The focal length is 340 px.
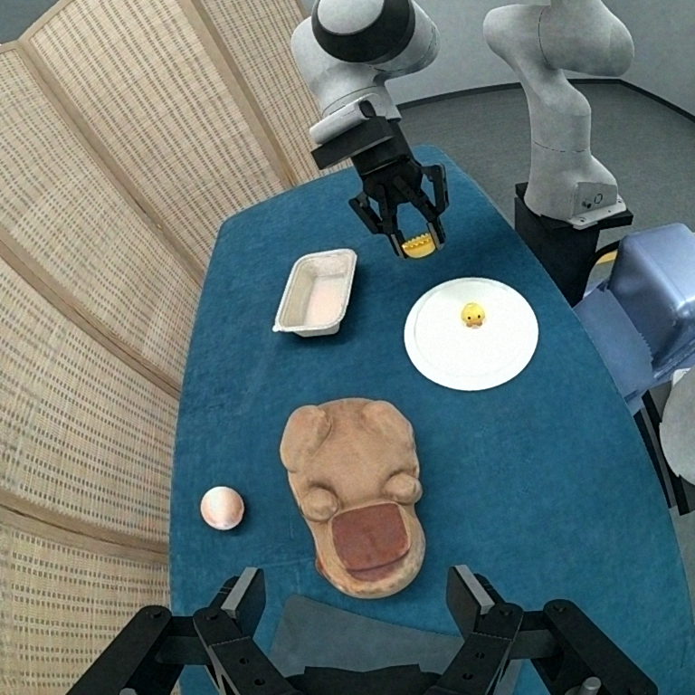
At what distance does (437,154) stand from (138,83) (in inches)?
36.18

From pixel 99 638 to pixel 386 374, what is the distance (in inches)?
32.57

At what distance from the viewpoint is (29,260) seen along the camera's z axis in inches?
20.37

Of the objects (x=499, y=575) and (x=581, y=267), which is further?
(x=581, y=267)

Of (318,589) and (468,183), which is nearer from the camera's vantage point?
(318,589)

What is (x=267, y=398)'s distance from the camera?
1.739 feet

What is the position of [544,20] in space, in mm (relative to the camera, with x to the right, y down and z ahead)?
(276, -458, 255)

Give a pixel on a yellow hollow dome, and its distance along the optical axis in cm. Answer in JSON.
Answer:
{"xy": [419, 248], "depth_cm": 40.7}

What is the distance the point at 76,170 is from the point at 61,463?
80.6 cm

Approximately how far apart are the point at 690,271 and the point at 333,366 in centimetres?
64.2

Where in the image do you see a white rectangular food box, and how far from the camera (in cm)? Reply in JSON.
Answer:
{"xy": [316, 300], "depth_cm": 61.5}

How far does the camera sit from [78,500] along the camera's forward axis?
50.3 cm

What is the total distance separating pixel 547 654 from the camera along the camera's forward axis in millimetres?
65

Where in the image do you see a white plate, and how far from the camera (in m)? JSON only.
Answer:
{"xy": [509, 311], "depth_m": 0.452}

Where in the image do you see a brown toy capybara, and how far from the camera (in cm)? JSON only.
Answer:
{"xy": [368, 467], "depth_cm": 30.1}

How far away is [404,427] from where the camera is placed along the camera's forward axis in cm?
32.4

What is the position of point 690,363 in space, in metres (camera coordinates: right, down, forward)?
(0.670, 0.031, 0.418)

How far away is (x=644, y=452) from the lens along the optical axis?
0.961ft

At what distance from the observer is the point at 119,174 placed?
83.8 centimetres

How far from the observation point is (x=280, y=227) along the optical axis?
32.44 inches

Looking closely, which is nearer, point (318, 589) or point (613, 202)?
point (318, 589)
